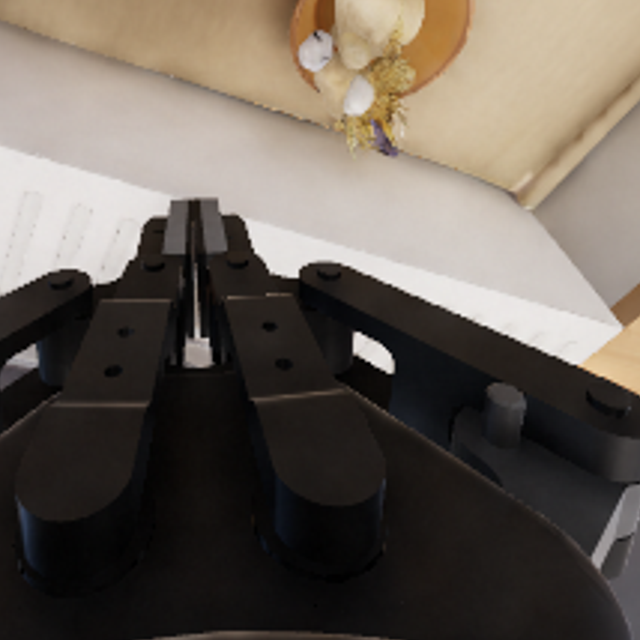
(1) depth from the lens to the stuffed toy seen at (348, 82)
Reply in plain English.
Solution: Relative to the camera, the stuffed toy seen at (348, 82) sits at a depth of 21.8 cm.
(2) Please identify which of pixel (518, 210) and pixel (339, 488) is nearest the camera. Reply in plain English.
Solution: Between pixel (339, 488) and pixel (518, 210), the nearer to the camera turns out to be pixel (339, 488).
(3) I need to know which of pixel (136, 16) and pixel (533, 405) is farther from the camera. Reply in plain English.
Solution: For pixel (136, 16) versus pixel (533, 405), the deeper object is pixel (136, 16).
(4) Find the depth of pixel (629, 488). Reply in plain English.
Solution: Measured from the camera, pixel (629, 488) is 9.1 cm away.
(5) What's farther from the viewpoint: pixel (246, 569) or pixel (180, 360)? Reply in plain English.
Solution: Between pixel (246, 569) and pixel (180, 360), the more distant from the lens is pixel (180, 360).
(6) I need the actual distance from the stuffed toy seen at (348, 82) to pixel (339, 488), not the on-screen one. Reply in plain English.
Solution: As the crow flies, the stuffed toy seen at (348, 82) to pixel (339, 488) is 19.3 cm.
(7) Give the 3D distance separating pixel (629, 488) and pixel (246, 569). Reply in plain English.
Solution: In the real scene, pixel (629, 488) and pixel (246, 569) are separated by 5.3 cm, point to point.
